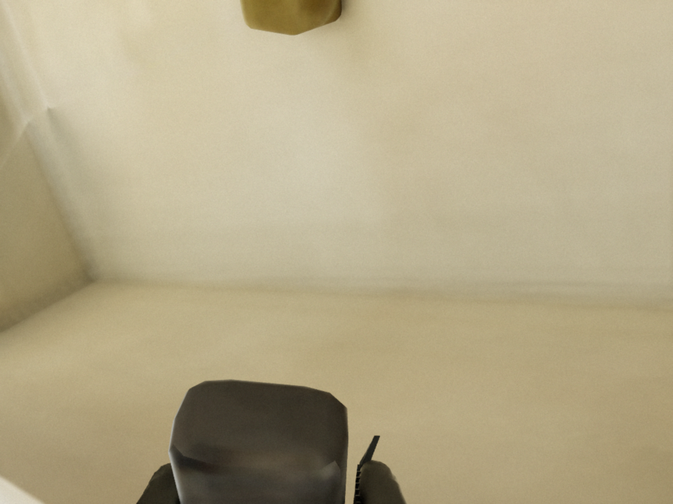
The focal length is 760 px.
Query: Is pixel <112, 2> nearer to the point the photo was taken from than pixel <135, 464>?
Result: No
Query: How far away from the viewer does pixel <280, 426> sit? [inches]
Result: 3.2 inches
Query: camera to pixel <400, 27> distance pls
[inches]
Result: 13.6 inches
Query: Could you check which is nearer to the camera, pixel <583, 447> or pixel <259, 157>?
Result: Pixel <583, 447>
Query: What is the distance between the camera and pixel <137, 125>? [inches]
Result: 21.3 inches
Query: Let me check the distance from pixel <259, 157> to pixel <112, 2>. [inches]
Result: 6.1 inches
